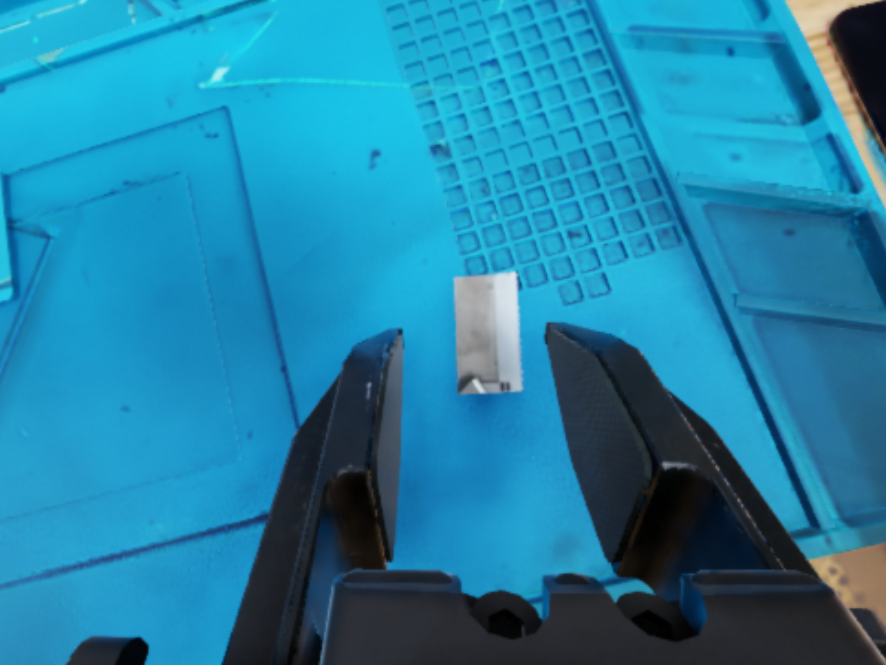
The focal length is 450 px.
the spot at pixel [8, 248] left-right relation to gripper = left
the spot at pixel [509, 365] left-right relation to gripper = right
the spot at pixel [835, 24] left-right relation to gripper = right
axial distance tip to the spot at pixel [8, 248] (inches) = 2
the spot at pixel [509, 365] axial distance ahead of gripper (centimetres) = 1
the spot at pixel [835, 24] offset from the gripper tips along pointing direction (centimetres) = 9
